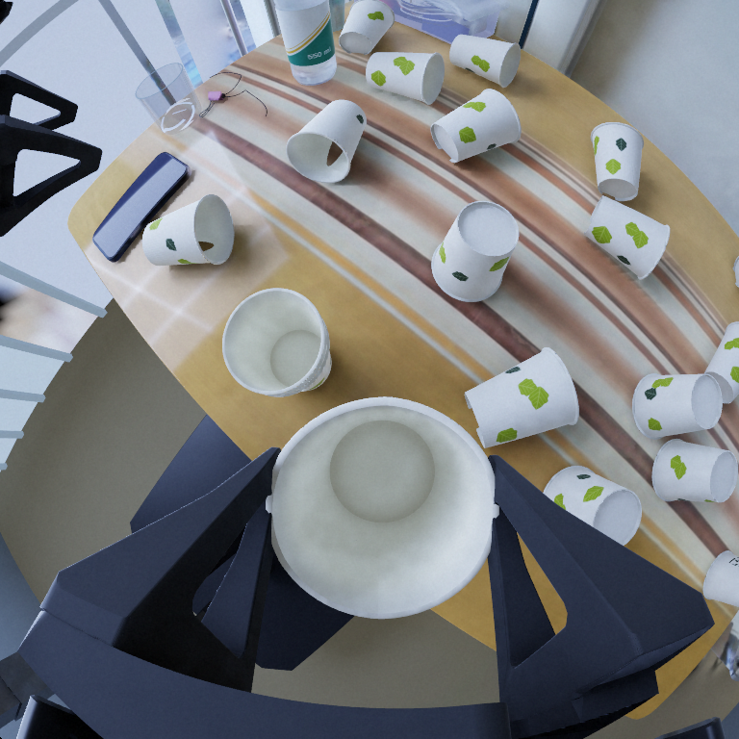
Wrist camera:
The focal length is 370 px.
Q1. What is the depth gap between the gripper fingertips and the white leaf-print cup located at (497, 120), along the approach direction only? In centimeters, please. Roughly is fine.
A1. Approximately 33 cm.

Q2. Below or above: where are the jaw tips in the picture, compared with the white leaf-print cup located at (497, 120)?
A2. Below.

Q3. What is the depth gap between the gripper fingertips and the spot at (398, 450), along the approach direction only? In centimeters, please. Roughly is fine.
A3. Approximately 5 cm.

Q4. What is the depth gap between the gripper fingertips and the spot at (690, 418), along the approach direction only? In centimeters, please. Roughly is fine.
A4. Approximately 12 cm.

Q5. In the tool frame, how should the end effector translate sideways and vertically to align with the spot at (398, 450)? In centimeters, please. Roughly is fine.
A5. 1 cm right and 4 cm down.

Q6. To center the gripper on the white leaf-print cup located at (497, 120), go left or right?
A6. Right.

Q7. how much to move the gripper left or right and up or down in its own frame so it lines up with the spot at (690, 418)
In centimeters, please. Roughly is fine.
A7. 28 cm right and 8 cm down.

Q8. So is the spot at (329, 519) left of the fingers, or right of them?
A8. Left.

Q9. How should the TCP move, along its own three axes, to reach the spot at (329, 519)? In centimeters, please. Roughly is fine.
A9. 2 cm left, 5 cm down and 2 cm forward.

